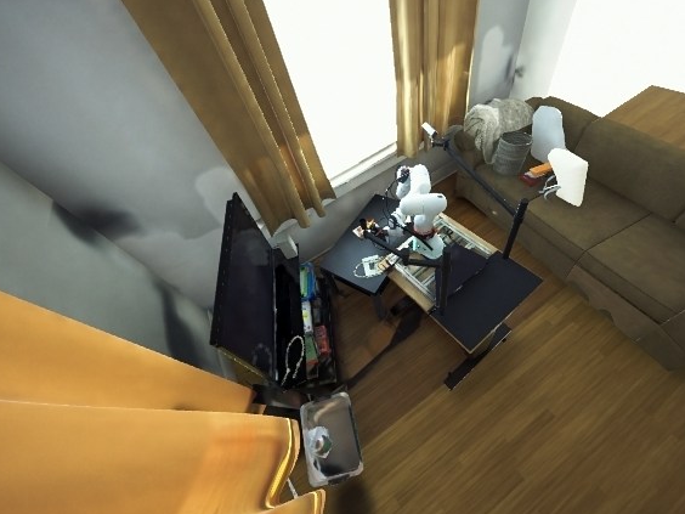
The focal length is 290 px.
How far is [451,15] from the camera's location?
1.855 meters

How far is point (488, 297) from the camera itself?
1584 mm

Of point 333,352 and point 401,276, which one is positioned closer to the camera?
point 401,276

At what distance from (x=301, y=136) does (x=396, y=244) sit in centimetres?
104.8

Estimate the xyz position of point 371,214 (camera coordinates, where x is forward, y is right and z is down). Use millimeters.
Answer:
(2561, 258, -374)

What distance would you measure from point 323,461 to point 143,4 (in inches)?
101.45

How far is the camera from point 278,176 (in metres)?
2.023

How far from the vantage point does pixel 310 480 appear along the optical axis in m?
1.720

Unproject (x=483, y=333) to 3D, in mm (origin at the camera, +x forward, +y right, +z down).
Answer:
(1482, 741, 400)

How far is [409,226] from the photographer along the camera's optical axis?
7.793 ft

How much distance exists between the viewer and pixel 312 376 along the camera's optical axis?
2.015 meters

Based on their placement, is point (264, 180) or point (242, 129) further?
point (264, 180)

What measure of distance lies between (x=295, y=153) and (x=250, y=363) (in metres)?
1.243

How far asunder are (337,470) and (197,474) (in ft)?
3.989

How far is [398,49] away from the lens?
74.02 inches

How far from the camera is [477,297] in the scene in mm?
1601

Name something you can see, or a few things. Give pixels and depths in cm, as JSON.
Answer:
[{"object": "television", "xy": [255, 334], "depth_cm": 161.0}, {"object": "clear tub", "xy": [338, 458], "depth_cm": 194.3}, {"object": "pale rounded slab", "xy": [552, 129], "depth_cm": 221.5}]

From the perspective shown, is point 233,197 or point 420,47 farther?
point 420,47
